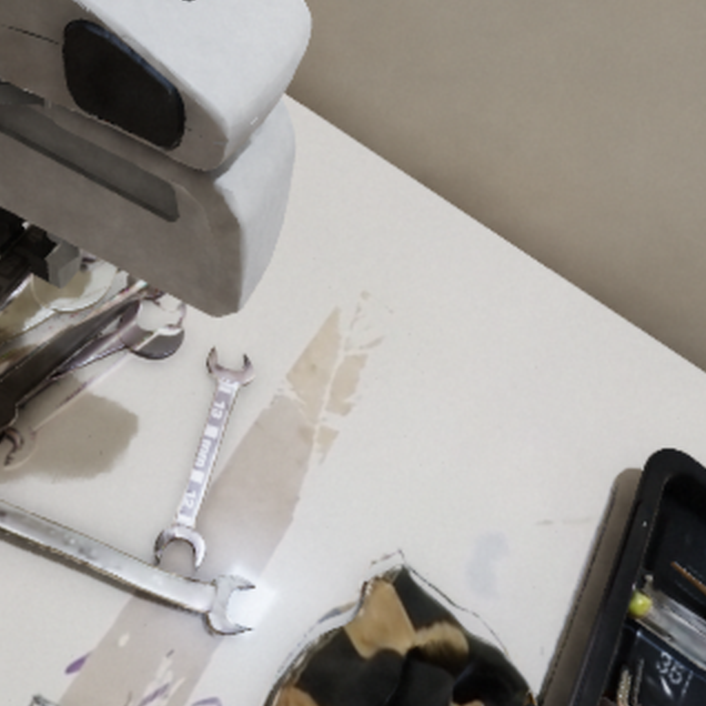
As far as I can tell, pixel (263, 129) is 0.20 m from the camera.
Measured from the camera, the yellow tipped screwdriver located at (700, 644) is 0.39 m away.
The open spanner located at (198, 476) is at a depth of 0.35 m.
From where the picture was taken, pixel (296, 347) is about 0.43 m away.
The depth of pixel (445, 156) is 0.56 m.
The camera sees pixel (471, 611) at a depth of 0.37 m.
The camera's distance to pixel (549, 671) comes out to 0.37 m.
The direct distance between the open spanner located at (198, 476) and pixel (471, 611) works out to 0.19 m.
